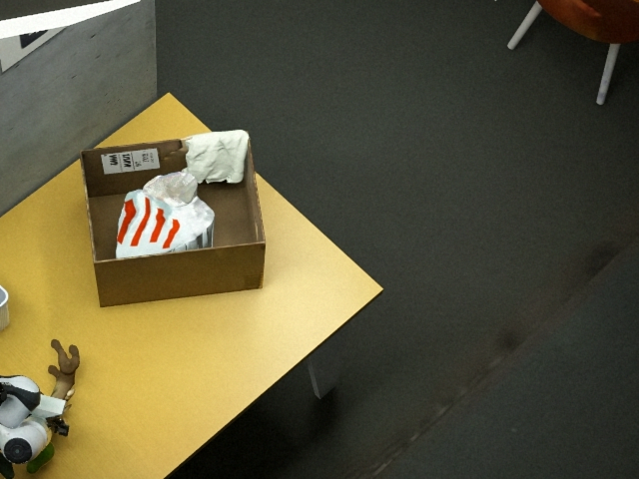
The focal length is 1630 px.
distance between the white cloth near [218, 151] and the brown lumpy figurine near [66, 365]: 0.7 m.
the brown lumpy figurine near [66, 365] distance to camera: 4.4 m.
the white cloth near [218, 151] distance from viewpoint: 4.6 m.
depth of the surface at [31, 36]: 4.2 m.
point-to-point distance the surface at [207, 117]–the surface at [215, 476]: 1.4 m.
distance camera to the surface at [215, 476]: 5.1 m.
